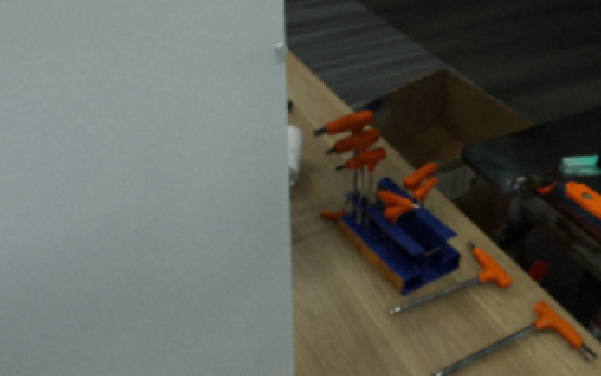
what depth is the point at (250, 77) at 437 millimetres
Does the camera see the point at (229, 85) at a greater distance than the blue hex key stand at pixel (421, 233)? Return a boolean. False
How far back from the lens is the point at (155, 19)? 389 millimetres
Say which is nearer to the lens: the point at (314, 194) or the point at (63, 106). The point at (63, 106)
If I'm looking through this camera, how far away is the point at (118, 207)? 451 millimetres
